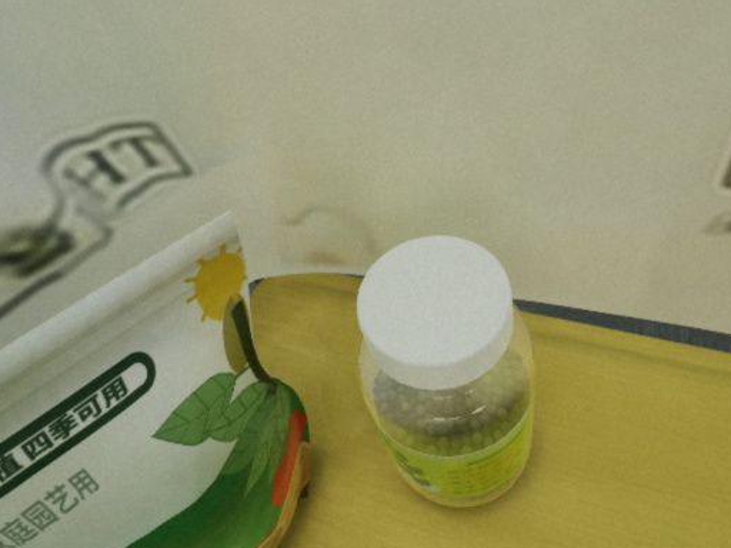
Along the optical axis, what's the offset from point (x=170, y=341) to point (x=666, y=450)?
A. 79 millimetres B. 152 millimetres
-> A
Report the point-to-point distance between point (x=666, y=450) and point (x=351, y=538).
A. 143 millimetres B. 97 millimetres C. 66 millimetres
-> A
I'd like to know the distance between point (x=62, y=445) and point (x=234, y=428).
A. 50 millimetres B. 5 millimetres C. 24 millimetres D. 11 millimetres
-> A
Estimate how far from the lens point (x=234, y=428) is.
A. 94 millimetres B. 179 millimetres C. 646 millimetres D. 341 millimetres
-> B
